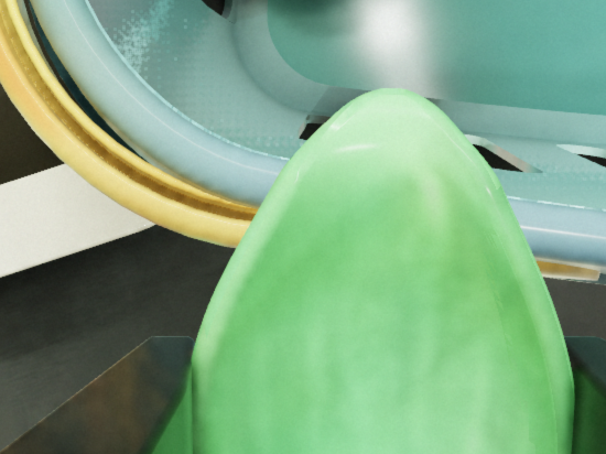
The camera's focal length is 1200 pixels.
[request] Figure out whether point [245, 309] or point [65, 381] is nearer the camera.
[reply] Point [245, 309]
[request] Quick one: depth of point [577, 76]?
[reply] 307 millimetres
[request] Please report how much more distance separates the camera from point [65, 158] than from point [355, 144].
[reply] 81 millimetres
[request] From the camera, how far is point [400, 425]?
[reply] 111 millimetres
